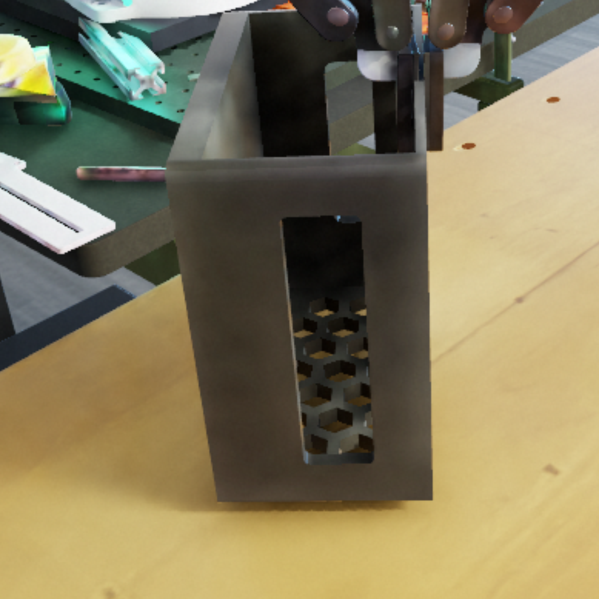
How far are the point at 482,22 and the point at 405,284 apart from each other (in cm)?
9.0

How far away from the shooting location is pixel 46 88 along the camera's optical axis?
2.657 feet

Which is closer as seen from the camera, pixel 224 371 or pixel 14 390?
pixel 224 371

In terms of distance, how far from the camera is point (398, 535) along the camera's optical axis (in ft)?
1.309

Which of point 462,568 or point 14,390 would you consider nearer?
point 462,568

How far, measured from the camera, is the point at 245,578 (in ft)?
1.276

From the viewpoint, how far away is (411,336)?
1.186ft

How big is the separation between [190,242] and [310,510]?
12.1cm

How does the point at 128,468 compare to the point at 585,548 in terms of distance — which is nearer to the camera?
the point at 585,548

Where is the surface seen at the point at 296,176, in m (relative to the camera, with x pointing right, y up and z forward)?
(-0.001, 0.036, 0.332)

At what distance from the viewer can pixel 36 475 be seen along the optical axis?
444 millimetres

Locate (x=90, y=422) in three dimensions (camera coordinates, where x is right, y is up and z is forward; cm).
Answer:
(-8.6, -5.0, 46.8)

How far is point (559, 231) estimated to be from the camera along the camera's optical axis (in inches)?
22.09

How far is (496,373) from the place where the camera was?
1.544 ft

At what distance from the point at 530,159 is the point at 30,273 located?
1.776 meters

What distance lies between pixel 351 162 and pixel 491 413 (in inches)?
6.25

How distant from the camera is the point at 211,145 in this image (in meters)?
0.356
